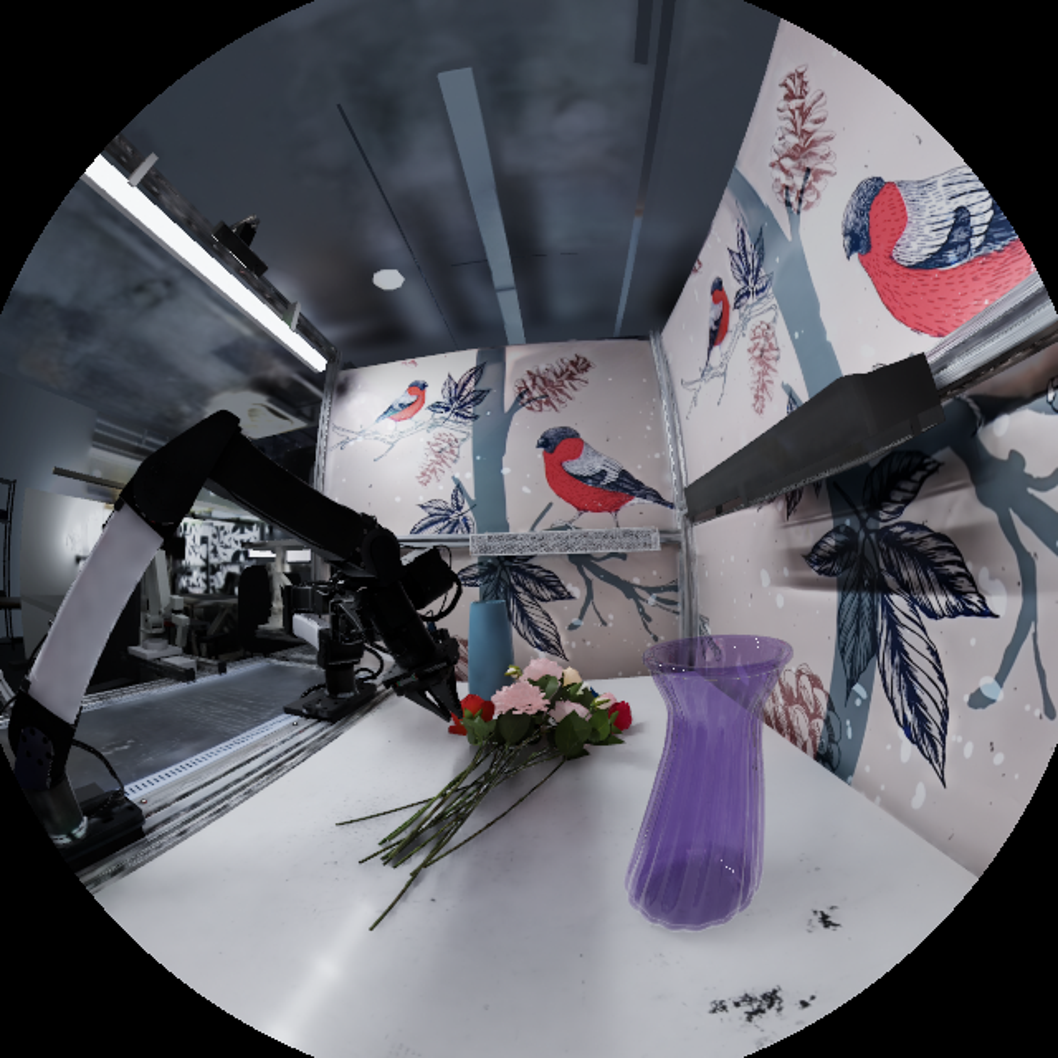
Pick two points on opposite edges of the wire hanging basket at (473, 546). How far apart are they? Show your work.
True span ~ 45.3 cm
Edges: (469, 544), (659, 538)
Span in pixels = sqrt((659 - 469)**2 + (544 - 538)**2) = 190 px
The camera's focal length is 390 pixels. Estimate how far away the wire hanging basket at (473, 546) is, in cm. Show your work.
Distance = focal length * true span / span in pixels = 390 * 45.3 / 190 = 93.0 cm
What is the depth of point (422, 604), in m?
0.495
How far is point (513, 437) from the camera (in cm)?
104.5
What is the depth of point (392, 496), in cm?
105.5
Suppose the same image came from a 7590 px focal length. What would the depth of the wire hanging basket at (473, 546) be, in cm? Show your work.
Distance = focal length * true span / span in pixels = 7590 * 45.3 / 190 = 1809.6 cm
